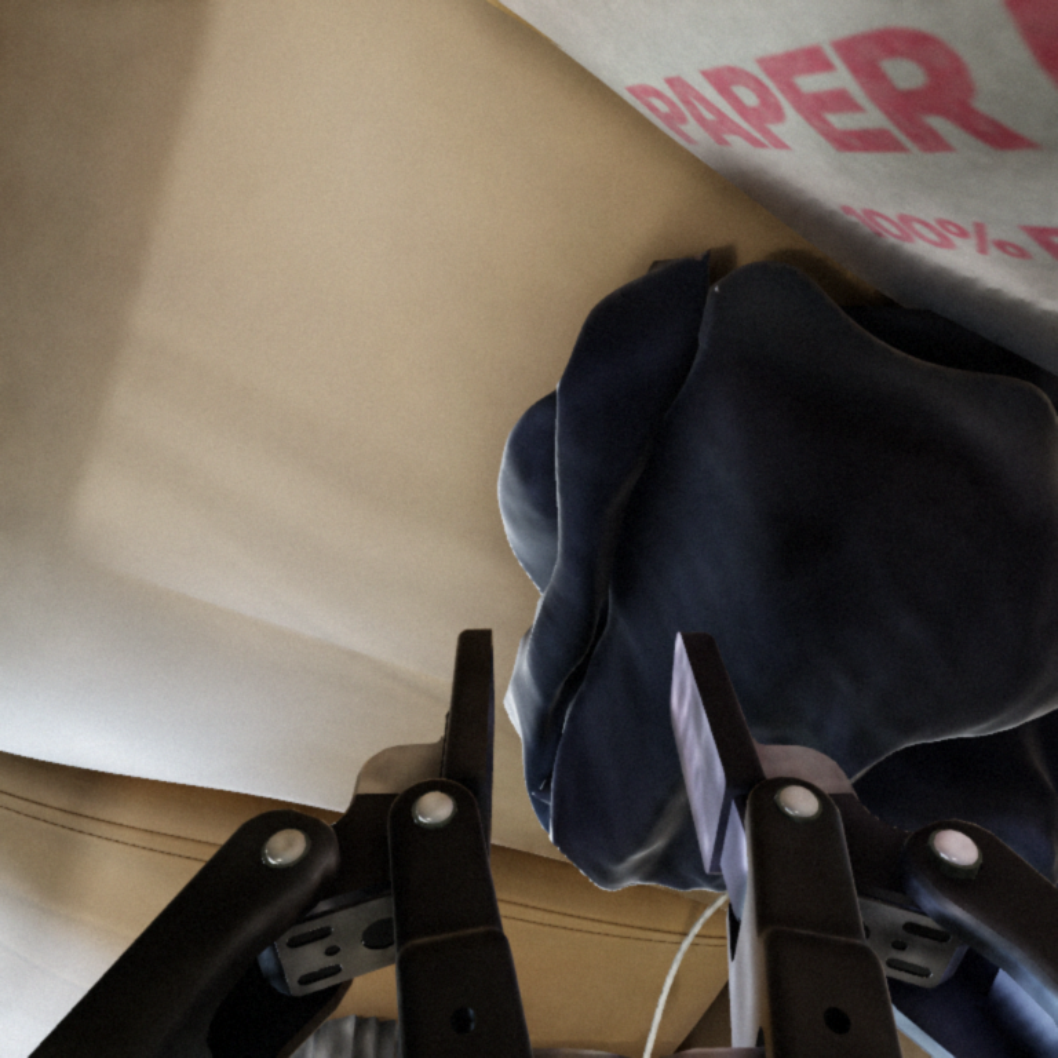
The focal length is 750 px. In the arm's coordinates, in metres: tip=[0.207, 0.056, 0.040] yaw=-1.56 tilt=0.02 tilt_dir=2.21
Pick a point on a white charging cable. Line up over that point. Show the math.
White charging cable: pixel (659, 1014)
Going straight down, the gripper lands at: (579, 586)
Offset right in the picture ≈ 0.053 m
Offset up in the picture ≈ -0.306 m
Picture right, in the arm's axes = (cos(yaw), sin(yaw)) = (cos(-1.56), sin(-1.56)) = (0.011, -1.000)
Picture up, in the arm's axes = (-sin(yaw), cos(yaw)) = (1.000, 0.011)
Move = offset right × picture right + offset up × picture up = 0.053 × (0.011, -1.000) + (-0.306) × (1.000, 0.011) = (-0.305, -0.056) m
Goal = tip + move = (0.207, 0.056) + (-0.305, -0.056) = (-0.098, 0.000) m
Length of the move = √((-0.305)² + (-0.056)²) = 0.310 m
Already lined up (within 0.02 m)? 0.310 ≥ 0.02, so no
